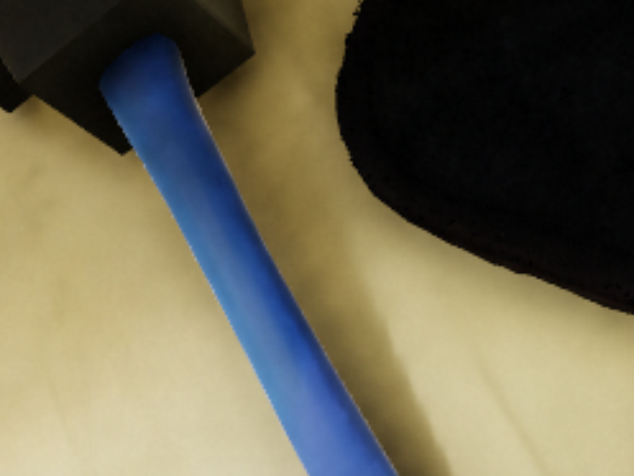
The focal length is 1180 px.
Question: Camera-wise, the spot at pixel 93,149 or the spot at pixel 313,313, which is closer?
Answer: spot at pixel 313,313

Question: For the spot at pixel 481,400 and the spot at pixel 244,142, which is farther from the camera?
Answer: spot at pixel 244,142

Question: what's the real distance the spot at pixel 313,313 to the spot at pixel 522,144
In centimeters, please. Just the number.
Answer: 5.8

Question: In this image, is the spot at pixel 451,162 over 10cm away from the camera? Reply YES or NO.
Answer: YES.

